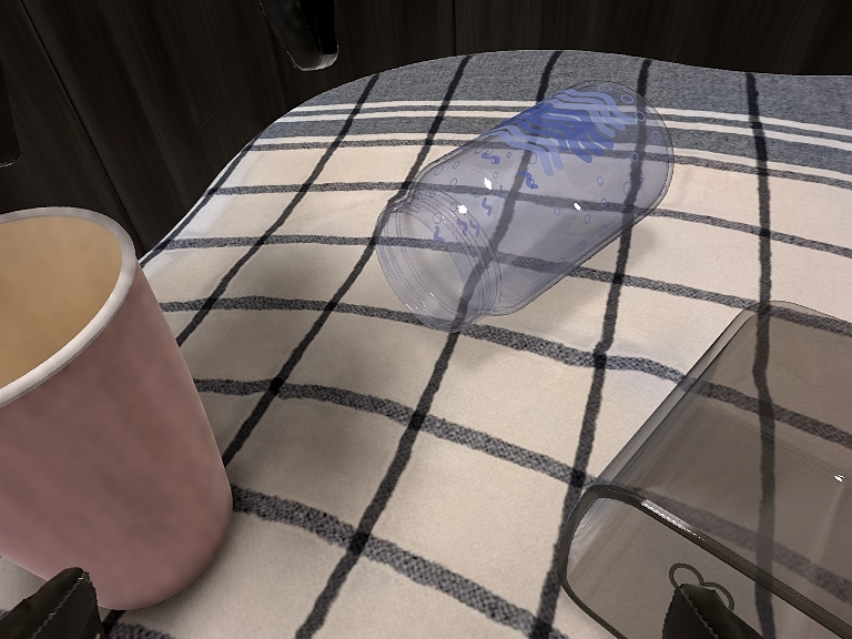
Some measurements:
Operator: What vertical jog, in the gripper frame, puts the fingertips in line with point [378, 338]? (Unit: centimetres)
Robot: Down 4.7 cm
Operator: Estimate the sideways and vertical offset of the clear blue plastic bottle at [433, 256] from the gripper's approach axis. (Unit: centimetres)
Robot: Right 2.4 cm; down 2.0 cm
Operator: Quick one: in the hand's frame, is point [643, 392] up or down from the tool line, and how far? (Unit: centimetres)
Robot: Down 4.4 cm
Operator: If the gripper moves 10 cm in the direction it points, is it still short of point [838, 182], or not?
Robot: Yep
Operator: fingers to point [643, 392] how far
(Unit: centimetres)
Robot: 16.4 cm
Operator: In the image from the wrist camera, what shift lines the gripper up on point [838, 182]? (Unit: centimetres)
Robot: Right 22.6 cm; up 0.6 cm
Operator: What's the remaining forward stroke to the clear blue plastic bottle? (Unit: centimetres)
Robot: 19.4 cm
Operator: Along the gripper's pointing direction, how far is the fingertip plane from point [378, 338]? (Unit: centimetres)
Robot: 16.3 cm
